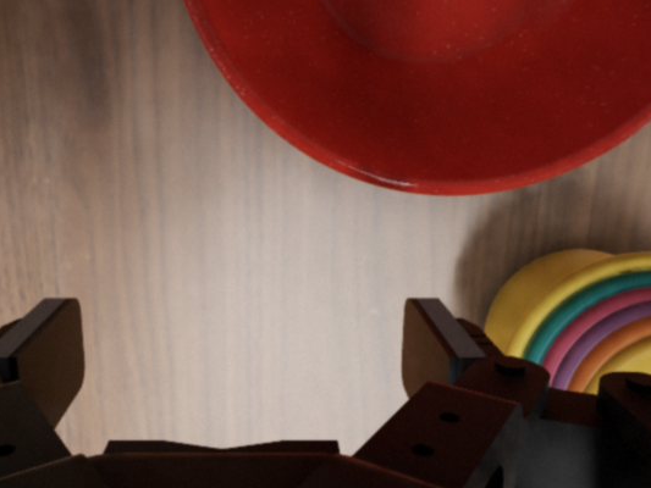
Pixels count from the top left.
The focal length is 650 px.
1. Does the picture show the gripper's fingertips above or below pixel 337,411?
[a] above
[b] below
a
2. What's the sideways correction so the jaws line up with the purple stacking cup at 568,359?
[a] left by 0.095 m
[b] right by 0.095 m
b
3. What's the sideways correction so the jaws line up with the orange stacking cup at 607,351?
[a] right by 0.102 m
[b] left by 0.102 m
a
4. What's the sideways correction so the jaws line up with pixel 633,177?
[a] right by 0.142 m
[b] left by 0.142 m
a
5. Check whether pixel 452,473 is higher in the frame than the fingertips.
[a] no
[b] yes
a
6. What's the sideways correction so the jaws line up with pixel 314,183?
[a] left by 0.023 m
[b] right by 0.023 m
b
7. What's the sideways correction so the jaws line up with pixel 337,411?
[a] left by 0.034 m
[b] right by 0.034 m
b
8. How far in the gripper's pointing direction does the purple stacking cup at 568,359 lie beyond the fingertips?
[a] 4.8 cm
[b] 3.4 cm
b
